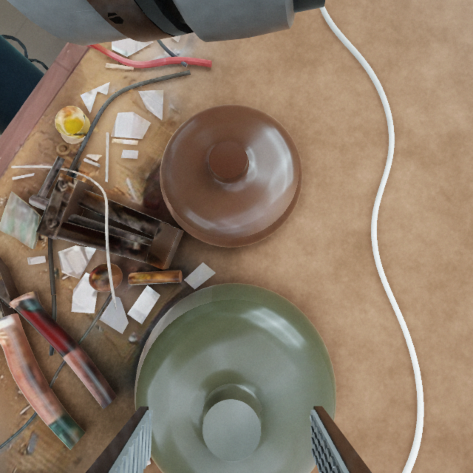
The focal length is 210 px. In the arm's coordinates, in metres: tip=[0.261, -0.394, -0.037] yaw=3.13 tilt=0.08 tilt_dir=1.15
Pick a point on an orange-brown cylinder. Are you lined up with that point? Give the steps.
Orange-brown cylinder: at (149, 276)
Going straight down, the gripper lands at: (234, 378)
Gap right in the picture ≈ -0.083 m
Gap up in the picture ≈ 0.071 m
Picture right, in the arm's axes = (cos(yaw), sin(yaw)) = (cos(3.13), sin(3.13)) = (-1.000, 0.012)
Picture up, in the arm's axes = (-sin(yaw), cos(yaw)) = (-0.012, -1.000)
Move = gap right × picture right + gap up × picture up = -0.083 × (-1.000, 0.012) + 0.071 × (-0.012, -1.000) = (0.082, -0.072) m
New position = tip + move = (0.261, -0.394) + (0.082, -0.072) = (0.343, -0.466) m
Length of the move = √(0.082² + (-0.072)²) = 0.109 m
Lined up (within 0.02 m)? 0.109 ≥ 0.02, so no
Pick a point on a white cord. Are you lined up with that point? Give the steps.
White cord: at (407, 468)
Going straight down, the gripper lands at: (234, 378)
Gap right in the picture ≈ 0.156 m
Gap up in the picture ≈ -0.101 m
Picture right, in the arm's axes = (cos(yaw), sin(yaw)) = (cos(3.13), sin(3.13)) = (-1.000, 0.012)
Picture up, in the arm's axes = (-sin(yaw), cos(yaw)) = (-0.012, -1.000)
Move = gap right × picture right + gap up × picture up = 0.156 × (-1.000, 0.012) + (-0.101) × (-0.012, -1.000) = (-0.155, 0.103) m
New position = tip + move = (0.261, -0.394) + (-0.155, 0.103) = (0.106, -0.291) m
Length of the move = √((-0.155)² + 0.103²) = 0.186 m
Lined up (within 0.02 m)? 0.186 ≥ 0.02, so no
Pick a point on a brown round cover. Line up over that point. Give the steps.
Brown round cover: at (221, 187)
Going straight down, the gripper lands at: (234, 378)
Gap right in the picture ≈ -0.012 m
Gap up in the picture ≈ 0.150 m
Picture right, in the arm's axes = (cos(yaw), sin(yaw)) = (cos(3.13), sin(3.13)) = (-1.000, 0.012)
Picture up, in the arm's axes = (-sin(yaw), cos(yaw)) = (-0.012, -1.000)
Move = gap right × picture right + gap up × picture up = -0.012 × (-1.000, 0.012) + 0.150 × (-0.012, -1.000) = (0.010, -0.150) m
New position = tip + move = (0.261, -0.394) + (0.010, -0.150) = (0.271, -0.544) m
Length of the move = √(0.010² + (-0.150)²) = 0.150 m
Already lined up (within 0.02 m)? 0.150 ≥ 0.02, so no
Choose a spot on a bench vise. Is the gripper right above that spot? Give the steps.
Bench vise: at (70, 208)
Going straight down, the gripper lands at: (234, 378)
Gap right in the picture ≈ -0.159 m
Gap up in the picture ≈ 0.135 m
Picture right, in the arm's axes = (cos(yaw), sin(yaw)) = (cos(3.13), sin(3.13)) = (-1.000, 0.012)
Picture up, in the arm's axes = (-sin(yaw), cos(yaw)) = (-0.012, -1.000)
Move = gap right × picture right + gap up × picture up = -0.159 × (-1.000, 0.012) + 0.135 × (-0.012, -1.000) = (0.157, -0.137) m
New position = tip + move = (0.261, -0.394) + (0.157, -0.137) = (0.418, -0.531) m
Length of the move = √(0.157² + (-0.137)²) = 0.208 m
Lined up (within 0.02 m)? 0.208 ≥ 0.02, so no
